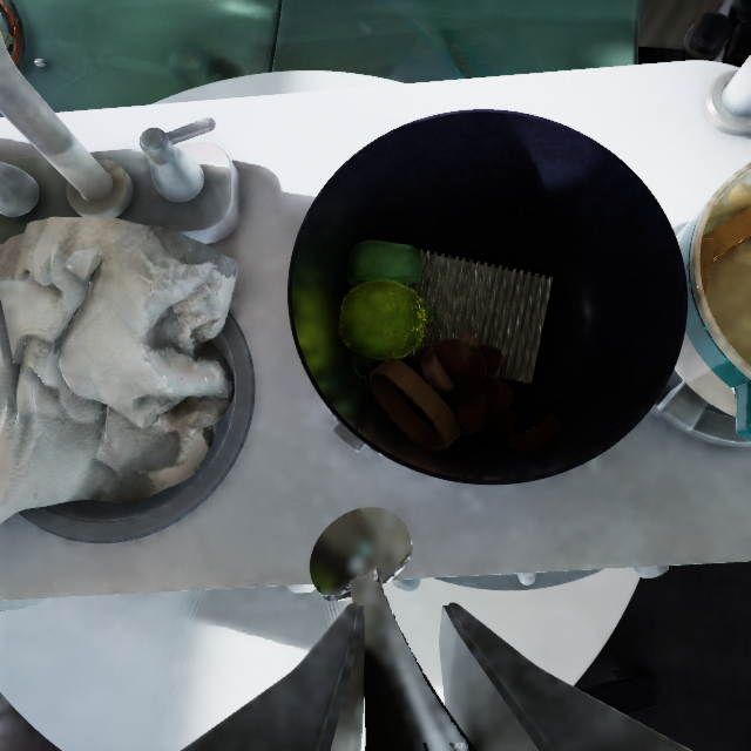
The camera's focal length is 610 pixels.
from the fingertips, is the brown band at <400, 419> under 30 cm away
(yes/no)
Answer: Yes.
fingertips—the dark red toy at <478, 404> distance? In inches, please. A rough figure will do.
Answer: It measures 7 in.
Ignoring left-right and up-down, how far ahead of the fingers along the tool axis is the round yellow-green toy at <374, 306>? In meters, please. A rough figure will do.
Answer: The round yellow-green toy at <374, 306>: 0.19 m.
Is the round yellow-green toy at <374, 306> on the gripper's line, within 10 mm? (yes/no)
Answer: No.
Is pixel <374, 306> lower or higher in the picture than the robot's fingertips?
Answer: Pixel <374, 306> is higher in the picture.
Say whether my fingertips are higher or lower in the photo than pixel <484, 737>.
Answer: In the photo, the fingertips appear higher than pixel <484, 737>.
